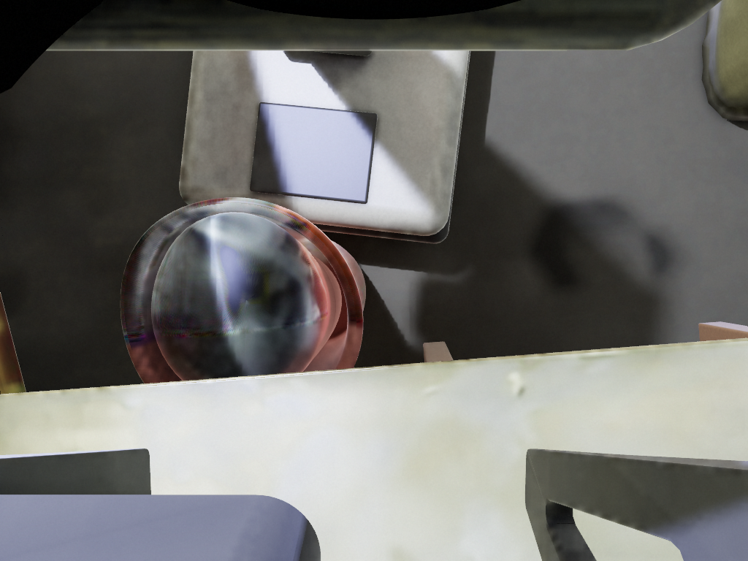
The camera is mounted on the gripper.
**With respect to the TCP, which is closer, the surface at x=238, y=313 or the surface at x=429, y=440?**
the surface at x=429, y=440

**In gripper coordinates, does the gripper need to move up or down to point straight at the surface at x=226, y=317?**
down

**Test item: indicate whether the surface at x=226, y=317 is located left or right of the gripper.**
left

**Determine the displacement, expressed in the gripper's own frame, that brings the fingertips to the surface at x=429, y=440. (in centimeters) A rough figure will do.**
4 centimetres to the right, 4 centimetres down and 13 centimetres forward

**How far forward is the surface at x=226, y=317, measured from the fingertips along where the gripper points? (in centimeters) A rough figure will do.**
about 41 centimetres

